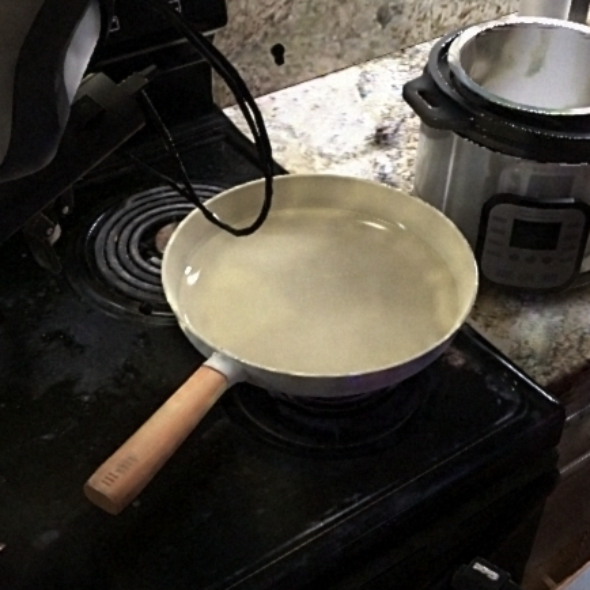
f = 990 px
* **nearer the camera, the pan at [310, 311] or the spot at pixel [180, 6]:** The pan at [310, 311].
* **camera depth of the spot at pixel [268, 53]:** 1321 millimetres.
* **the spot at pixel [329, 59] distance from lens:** 1390 millimetres.
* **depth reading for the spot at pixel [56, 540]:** 752 millimetres.
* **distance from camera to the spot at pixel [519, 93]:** 1132 millimetres.
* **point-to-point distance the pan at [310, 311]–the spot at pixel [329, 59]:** 596 millimetres.
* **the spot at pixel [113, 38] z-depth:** 1029 millimetres.
